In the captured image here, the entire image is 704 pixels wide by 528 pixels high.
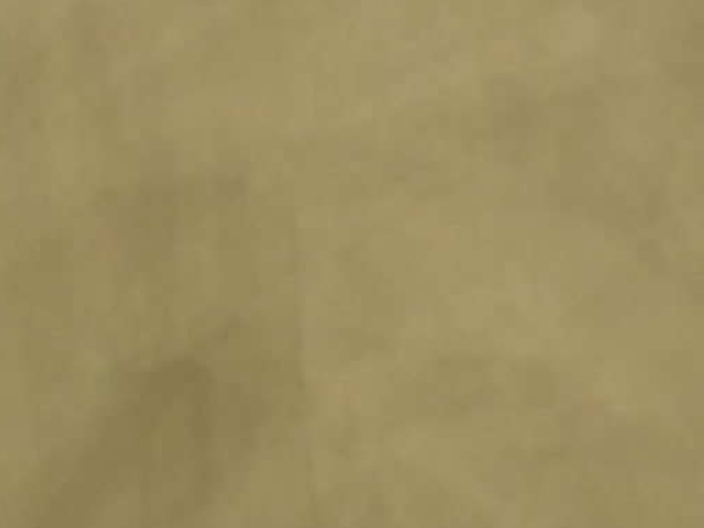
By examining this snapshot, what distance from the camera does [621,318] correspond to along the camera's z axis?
0.249 ft

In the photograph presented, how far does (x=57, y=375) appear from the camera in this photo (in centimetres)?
10.4

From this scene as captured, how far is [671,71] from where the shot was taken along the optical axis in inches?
2.65

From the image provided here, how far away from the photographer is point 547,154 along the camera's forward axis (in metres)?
0.076

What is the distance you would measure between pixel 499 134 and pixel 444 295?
0.012 metres

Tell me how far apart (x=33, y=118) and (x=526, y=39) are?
3.0cm

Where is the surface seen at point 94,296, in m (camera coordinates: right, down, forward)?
(-0.016, 0.002, 0.099)

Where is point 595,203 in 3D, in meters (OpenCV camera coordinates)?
(0.011, -0.003, 0.075)

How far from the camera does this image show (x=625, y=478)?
0.263 ft

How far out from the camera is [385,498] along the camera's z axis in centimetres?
10.2

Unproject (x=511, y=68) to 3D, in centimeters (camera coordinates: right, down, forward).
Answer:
(0.7, -0.9, 7.5)

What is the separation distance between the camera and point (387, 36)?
7.9 cm

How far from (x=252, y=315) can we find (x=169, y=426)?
0.046ft

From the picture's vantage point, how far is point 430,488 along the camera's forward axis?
0.320 feet

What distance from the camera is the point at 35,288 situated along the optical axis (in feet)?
0.322

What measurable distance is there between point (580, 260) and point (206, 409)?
0.036m

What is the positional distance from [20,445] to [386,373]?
30mm
